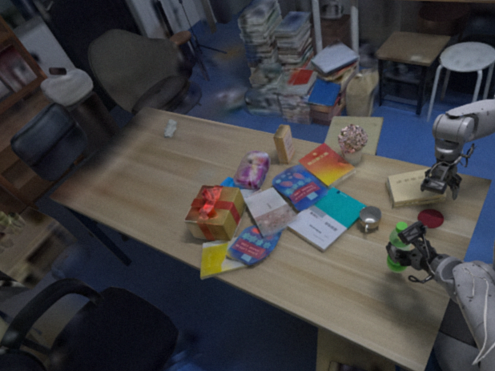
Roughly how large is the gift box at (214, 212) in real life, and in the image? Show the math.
Actual size ~ 23.1 cm
Endpoints: (205, 238), (225, 186)
Size in the image = sqrt((225 - 205)**2 + (238 - 186)**2) = 56 px
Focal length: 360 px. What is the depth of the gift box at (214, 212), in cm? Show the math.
Distance from the camera = focal length * actual size / size in the image = 360 * 23.1 / 56 = 148.5 cm
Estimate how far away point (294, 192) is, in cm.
149.8
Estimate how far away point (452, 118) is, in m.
1.08
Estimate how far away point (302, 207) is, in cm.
145.2
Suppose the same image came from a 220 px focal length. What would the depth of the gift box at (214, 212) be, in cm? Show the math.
Distance from the camera = focal length * actual size / size in the image = 220 * 23.1 / 56 = 90.8 cm
